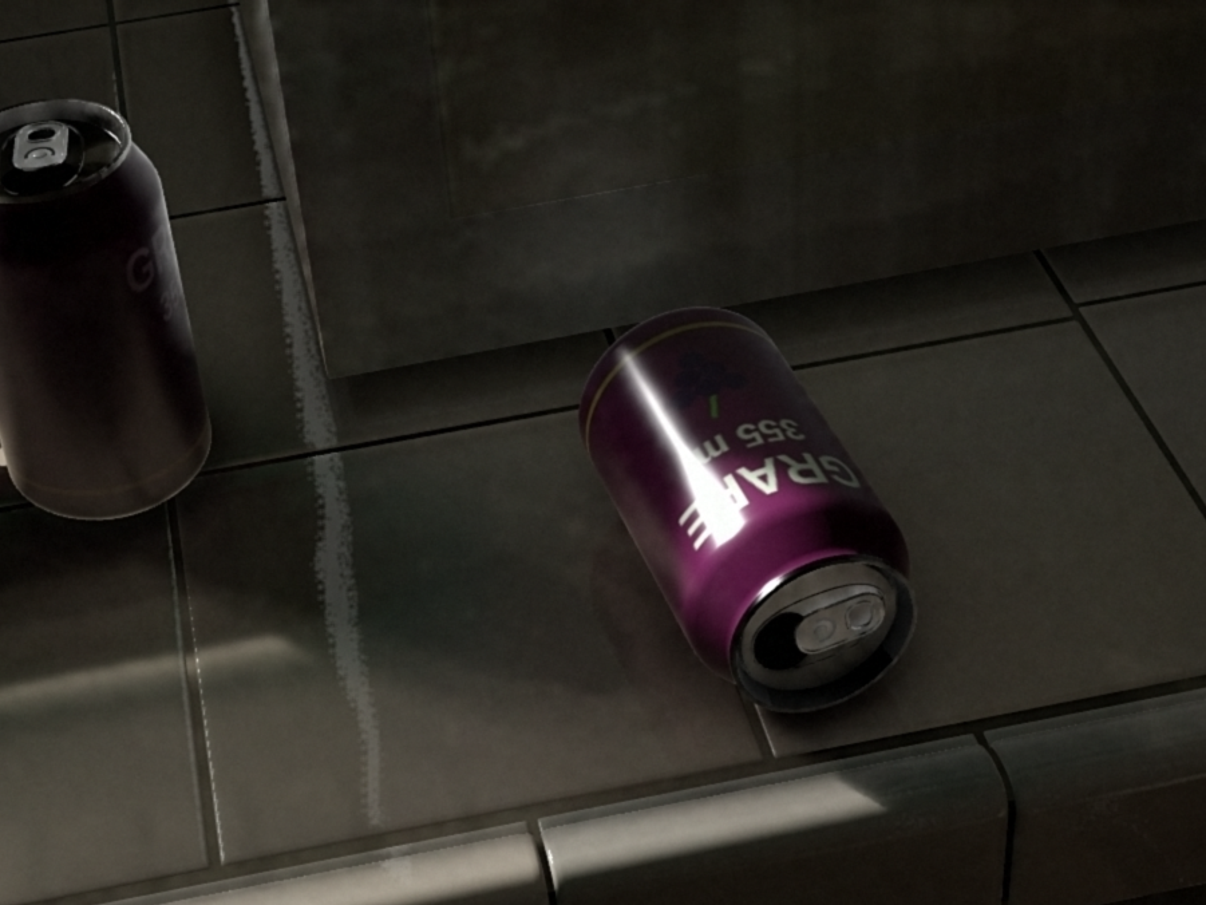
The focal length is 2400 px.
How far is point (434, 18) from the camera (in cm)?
70.2
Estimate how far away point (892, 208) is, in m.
0.780
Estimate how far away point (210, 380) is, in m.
0.812
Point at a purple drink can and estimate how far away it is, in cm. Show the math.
Position in the image: (58, 241)
Endpoints: (22, 103), (136, 513)
Apparent size = √((136 - 22)² + (513 - 103)²) = 426 px
True size ≈ 13.0 cm
Distance from the camera = focal length × true size / apparent size = 2400 × 13.0 / 426 = 73.2 cm
